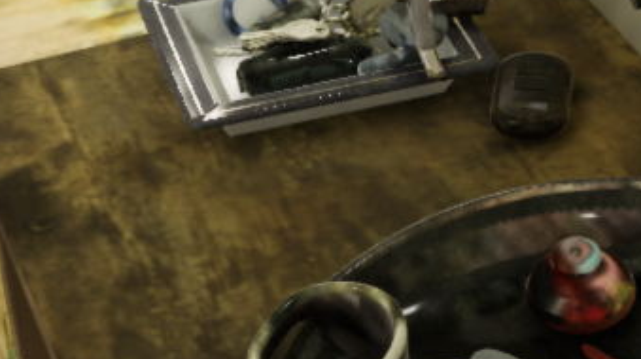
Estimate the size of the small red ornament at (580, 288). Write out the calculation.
Physical size ≈ 4.6 cm
Opposite edges: (535, 266), (627, 312)
Size in pixels = √((627 - 535)² + (312 - 266)²) = 103 px
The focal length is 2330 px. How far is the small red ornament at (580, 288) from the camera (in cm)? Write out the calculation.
Depth = focal length × physical size / size in pixels = 2330 × 4.6 / 103 = 104.1 cm
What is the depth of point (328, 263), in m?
1.094
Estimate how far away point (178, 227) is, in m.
1.127
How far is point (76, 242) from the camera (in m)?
1.121
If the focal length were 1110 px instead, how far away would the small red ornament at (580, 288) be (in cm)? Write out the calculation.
Depth = focal length × physical size / size in pixels = 1110 × 4.6 / 103 = 49.6 cm
